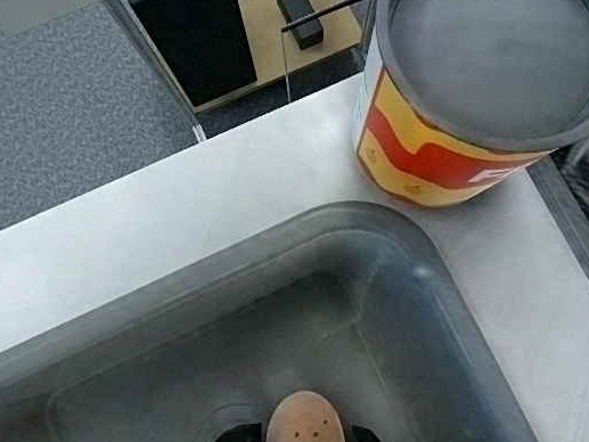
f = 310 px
Q1. Depth order question: does the spot at pixel column 166, row 295 come after the spot at pixel column 444, row 67 going away from the camera? Answer yes or no.
A1. yes

Q2. Depth order question: does the spot at pixel column 129, row 411 come after the can at column 541, row 10 going away from the camera? Answer yes or no.
A2. yes

Q3. Depth order question: does the spot at pixel column 180, row 185 come after the spot at pixel column 255, row 416 going away from the camera? Answer yes or no.
A3. no

Q4. Depth order question: does the spot at pixel column 86, row 113 come after the spot at pixel column 234, row 408 going away from the camera? Answer yes or no.
A4. yes

Q5. What is the direct line distance between the spot at pixel column 86, row 113 and the can at column 541, row 10?
A5. 101.5 cm

